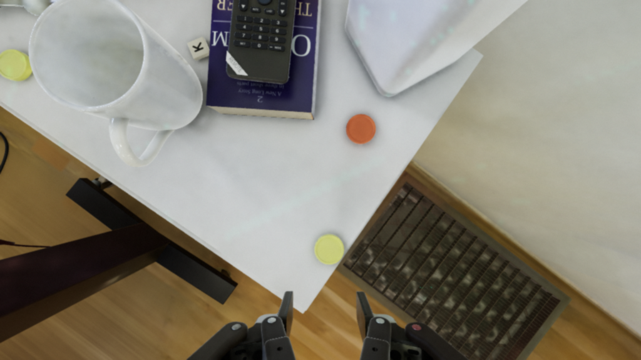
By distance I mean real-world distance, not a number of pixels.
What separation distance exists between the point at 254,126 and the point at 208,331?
955 millimetres

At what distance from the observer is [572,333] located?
2.924ft

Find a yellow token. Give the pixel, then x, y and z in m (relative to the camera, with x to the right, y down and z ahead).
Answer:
[330, 242], at (0.011, 0.069, 0.256)

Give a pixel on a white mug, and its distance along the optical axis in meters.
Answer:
(102,82), 0.210 meters

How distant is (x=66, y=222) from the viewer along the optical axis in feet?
2.87

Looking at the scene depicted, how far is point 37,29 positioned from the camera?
160 millimetres

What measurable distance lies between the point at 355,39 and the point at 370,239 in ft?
2.61

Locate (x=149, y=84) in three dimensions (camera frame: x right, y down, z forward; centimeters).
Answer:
(-12.3, -6.9, 16.7)

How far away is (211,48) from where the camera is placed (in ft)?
0.76

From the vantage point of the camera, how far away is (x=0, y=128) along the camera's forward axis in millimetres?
872

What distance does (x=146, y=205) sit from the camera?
0.865 ft

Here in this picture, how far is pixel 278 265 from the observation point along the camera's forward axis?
262 mm

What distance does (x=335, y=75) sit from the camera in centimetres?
26.1

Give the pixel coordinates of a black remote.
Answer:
(264, 43)

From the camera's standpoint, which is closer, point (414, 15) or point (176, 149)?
point (414, 15)

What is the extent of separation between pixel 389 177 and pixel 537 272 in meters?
1.04

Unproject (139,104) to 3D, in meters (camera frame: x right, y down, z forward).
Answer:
(-0.134, -0.056, 0.172)

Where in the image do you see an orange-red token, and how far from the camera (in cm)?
(364, 134), 25.6 cm

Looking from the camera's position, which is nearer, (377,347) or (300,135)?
(377,347)

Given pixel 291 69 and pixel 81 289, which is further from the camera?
pixel 81 289

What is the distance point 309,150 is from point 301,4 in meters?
0.14
